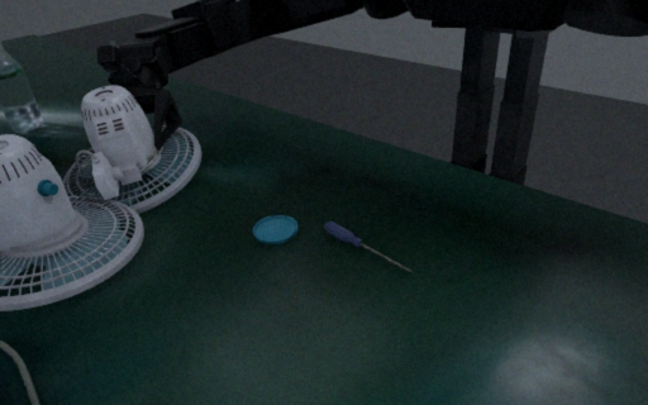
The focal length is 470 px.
1. Which is at a greater distance from the camera, the blue round cap at (285, 225) or pixel (517, 114)?
pixel (517, 114)
2. Which is at a greater distance from the camera, the plastic water bottle at (20, 106) or pixel (355, 239)?
the plastic water bottle at (20, 106)
3. Which is at a greater distance from the camera, the purple handled screwdriver at (357, 242) or pixel (475, 66)?
pixel (475, 66)
4. Which is at a greater distance from the camera, pixel (317, 20) or pixel (603, 22)?
pixel (317, 20)
5. Which is at a greater distance from the camera, pixel (606, 0) or pixel (284, 25)?
pixel (284, 25)
6. Give me the depth of the white desk fan at (105, 130). Give it in centimeters.
around 63.8 cm
